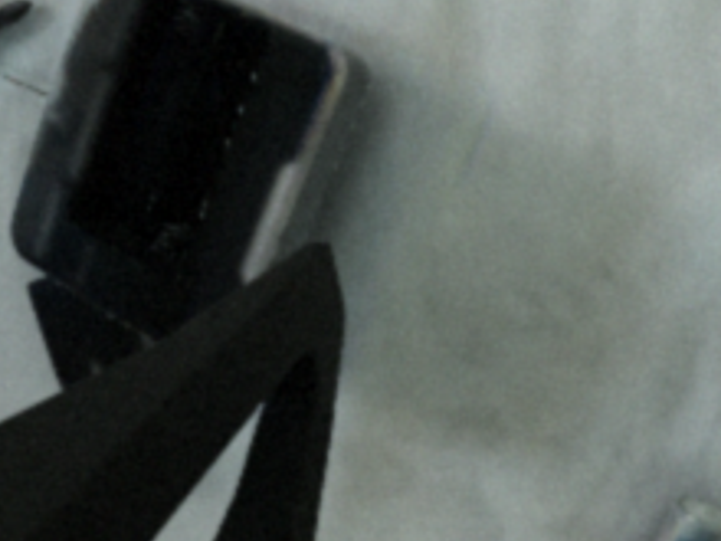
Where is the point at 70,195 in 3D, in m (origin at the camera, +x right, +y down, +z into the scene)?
(-0.062, -0.014, 0.153)

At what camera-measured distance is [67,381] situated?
7.49 inches

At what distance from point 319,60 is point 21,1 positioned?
99 millimetres

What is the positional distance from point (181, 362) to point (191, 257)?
0.269 feet

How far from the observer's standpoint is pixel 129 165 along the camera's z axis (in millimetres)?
164

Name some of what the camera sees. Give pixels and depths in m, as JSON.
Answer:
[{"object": "boxy electronic gadget", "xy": [155, 116], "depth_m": 0.161}]

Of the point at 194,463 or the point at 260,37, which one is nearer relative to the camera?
the point at 194,463

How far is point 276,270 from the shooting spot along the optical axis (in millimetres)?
90

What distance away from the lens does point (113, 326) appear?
184 millimetres

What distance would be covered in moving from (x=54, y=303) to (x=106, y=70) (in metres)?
0.07

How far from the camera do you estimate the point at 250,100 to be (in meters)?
0.14

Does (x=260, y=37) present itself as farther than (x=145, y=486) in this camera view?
Yes

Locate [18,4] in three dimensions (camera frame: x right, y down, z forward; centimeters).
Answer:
(-9.4, -6.4, 17.9)

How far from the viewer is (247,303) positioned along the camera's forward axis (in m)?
0.08

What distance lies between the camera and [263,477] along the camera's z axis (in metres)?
0.09

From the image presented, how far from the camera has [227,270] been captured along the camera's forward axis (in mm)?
146
